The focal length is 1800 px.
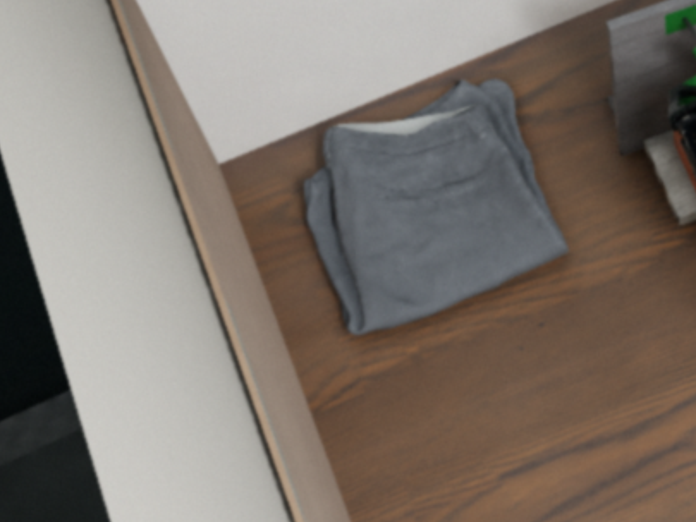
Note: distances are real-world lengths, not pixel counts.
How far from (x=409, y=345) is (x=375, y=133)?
290 mm

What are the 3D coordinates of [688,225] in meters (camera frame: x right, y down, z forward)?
(0.410, -0.042, 2.166)

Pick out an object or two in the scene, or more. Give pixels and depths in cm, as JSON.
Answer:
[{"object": "folded grey trousers", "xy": [463, 232], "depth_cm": 218.1}]

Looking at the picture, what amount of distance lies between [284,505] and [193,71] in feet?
2.590

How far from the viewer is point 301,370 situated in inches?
85.62

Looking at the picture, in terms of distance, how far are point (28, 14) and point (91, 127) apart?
11.6 centimetres

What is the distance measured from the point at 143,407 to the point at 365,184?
1307 millimetres

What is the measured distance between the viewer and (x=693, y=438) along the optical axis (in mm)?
2049

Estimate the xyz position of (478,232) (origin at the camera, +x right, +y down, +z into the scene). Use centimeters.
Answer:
(15.8, -3.4, 217.5)

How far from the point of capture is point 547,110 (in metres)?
2.270

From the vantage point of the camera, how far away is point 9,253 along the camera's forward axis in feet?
8.500

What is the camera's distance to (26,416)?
2.968 metres

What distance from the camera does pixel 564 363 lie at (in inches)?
83.37

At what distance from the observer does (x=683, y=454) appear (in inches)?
80.45

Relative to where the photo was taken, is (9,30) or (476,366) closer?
(9,30)

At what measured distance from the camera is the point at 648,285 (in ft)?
7.024
